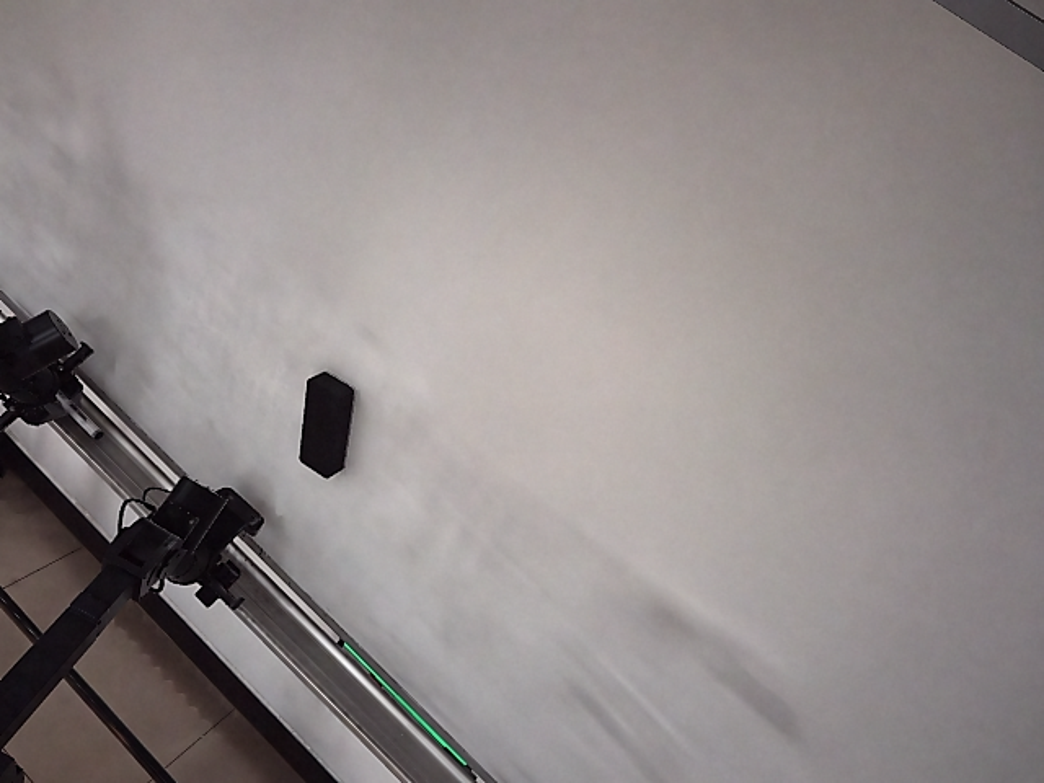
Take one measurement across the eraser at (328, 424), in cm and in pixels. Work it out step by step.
Physical span ≈ 5.5 cm
Opposite edges: (303, 421), (350, 428)
Span in the image = sqrt((350 - 303)^2 + (428 - 421)^2) = 48 px
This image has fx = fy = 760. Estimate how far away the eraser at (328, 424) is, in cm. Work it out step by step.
Depth = focal length * physical span / span in the image = 760 * 5.5 / 48 = 87.1 cm
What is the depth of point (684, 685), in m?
0.777
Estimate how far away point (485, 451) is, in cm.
79.8
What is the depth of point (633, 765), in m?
0.859
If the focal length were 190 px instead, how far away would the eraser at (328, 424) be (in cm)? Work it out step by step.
Depth = focal length * physical span / span in the image = 190 * 5.5 / 48 = 21.8 cm
